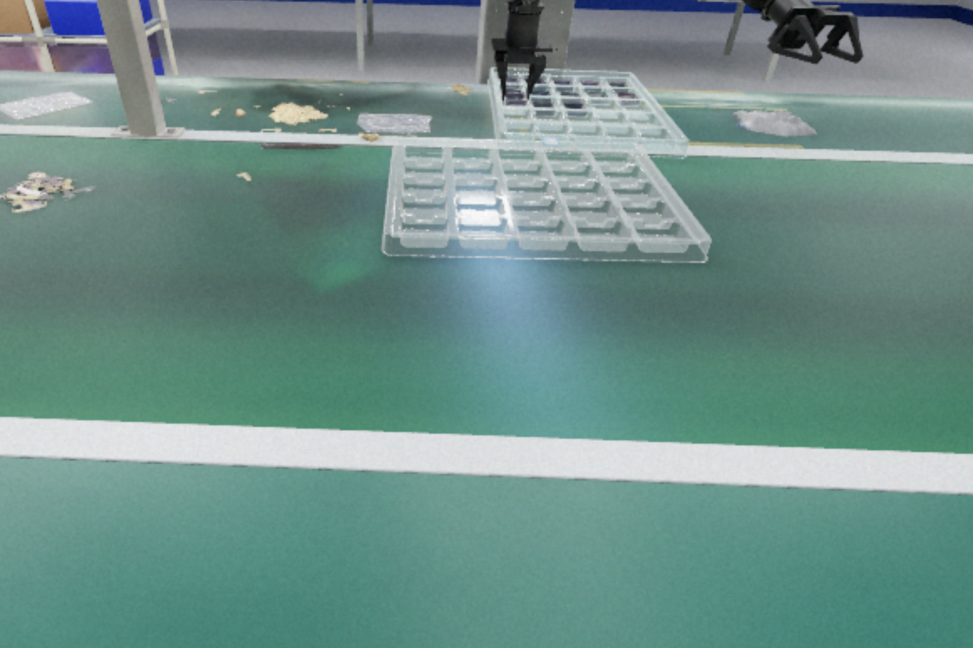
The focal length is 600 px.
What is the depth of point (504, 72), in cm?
106.7
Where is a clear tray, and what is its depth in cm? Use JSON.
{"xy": [498, 213], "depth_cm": 80.3}
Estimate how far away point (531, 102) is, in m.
1.140
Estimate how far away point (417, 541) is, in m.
0.414
